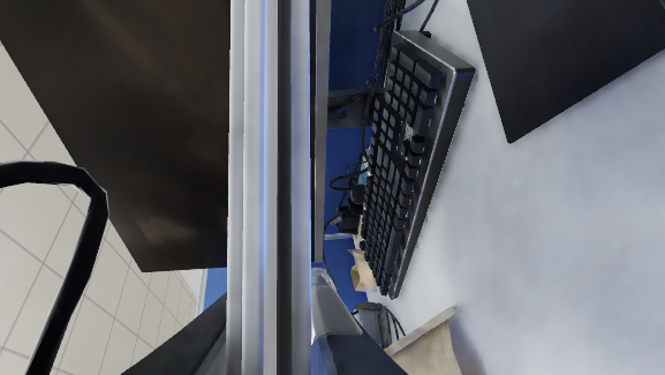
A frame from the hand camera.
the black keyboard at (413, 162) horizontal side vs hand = right
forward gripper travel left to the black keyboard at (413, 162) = 11 inches
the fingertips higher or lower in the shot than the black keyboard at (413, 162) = lower
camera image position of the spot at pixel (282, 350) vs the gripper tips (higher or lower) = lower
